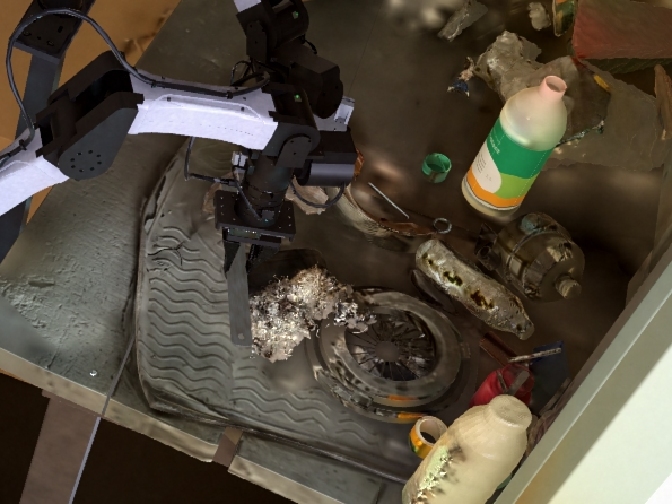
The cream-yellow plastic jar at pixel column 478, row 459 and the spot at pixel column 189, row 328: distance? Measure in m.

0.46 meters

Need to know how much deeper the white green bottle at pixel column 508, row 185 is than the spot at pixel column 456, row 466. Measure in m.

0.46 meters

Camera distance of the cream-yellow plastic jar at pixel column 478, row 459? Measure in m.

1.83 meters

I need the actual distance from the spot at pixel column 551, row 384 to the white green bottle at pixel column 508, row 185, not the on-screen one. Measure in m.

0.35 meters

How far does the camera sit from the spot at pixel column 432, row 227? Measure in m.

2.32 meters

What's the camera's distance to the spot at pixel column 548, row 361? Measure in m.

2.09 meters

